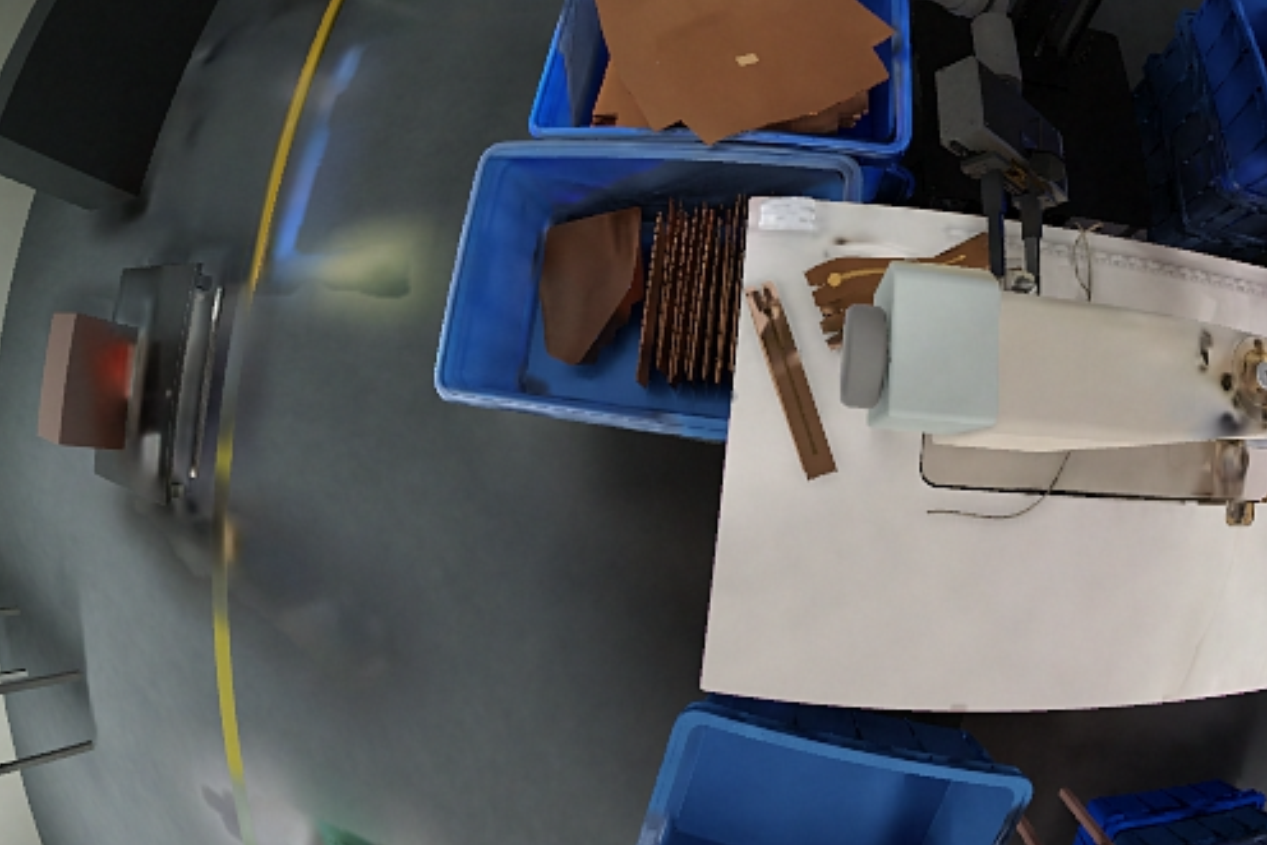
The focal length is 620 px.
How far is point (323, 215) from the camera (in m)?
1.704
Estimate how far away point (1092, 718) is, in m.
1.142
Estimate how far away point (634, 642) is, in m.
1.370
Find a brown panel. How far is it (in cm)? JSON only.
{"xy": [736, 62], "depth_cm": 76.4}
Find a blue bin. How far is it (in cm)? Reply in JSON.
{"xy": [1250, 44], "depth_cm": 69.9}
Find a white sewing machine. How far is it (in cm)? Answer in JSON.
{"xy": [1150, 404], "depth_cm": 35.9}
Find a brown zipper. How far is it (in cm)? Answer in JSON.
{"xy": [795, 376], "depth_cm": 61.5}
